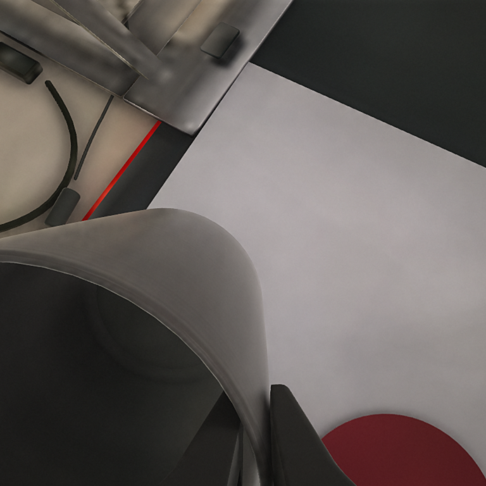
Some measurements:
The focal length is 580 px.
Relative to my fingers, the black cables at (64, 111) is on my left.
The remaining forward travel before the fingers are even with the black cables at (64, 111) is 23.7 cm.
